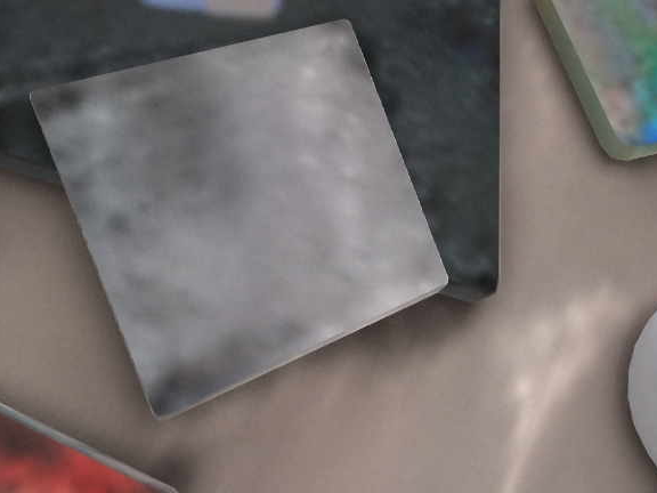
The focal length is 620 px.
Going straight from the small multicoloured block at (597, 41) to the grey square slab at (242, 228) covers 14.6 cm.
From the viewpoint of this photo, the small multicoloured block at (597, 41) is 22.0 cm away.
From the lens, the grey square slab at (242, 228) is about 16.3 cm away.
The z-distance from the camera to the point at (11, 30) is 18.2 cm.
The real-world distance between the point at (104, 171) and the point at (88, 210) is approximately 1.2 cm.
